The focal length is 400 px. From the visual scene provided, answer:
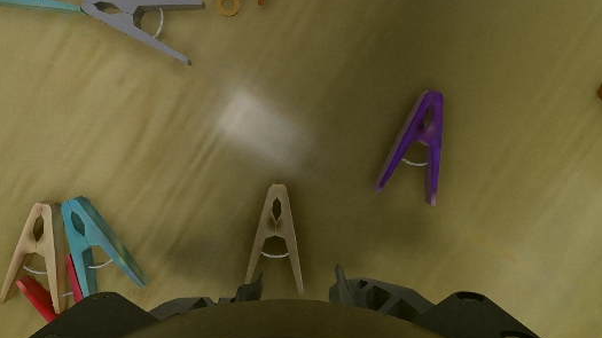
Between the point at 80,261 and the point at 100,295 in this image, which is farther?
the point at 80,261

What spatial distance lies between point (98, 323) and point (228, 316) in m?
0.05

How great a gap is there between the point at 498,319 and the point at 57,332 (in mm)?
80

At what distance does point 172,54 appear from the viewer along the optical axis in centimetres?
18.6

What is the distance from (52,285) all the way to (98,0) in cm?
13.9

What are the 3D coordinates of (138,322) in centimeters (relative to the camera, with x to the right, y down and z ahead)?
(-3.0, 2.8, 7.3)

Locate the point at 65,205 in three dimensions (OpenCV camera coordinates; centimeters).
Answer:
(-11.4, 1.8, 19.0)

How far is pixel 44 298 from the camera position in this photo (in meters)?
0.20

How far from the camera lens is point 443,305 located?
8.4 cm

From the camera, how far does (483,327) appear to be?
7.3 centimetres

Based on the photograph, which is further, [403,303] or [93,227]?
[93,227]

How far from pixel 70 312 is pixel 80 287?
0.442 feet

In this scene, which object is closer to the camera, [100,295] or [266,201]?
[100,295]

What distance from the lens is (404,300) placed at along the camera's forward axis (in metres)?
0.11

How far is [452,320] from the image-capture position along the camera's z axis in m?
0.08

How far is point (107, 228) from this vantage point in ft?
0.65

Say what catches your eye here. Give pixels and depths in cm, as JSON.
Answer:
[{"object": "purple clothespin", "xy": [432, 160], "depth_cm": 19.4}, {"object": "blue clothespin", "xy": [81, 214], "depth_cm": 19.1}, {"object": "grey clothespin", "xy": [94, 5], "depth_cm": 18.4}, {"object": "beige clothespin", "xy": [49, 245], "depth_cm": 19.1}]

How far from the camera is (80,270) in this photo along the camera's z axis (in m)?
0.19
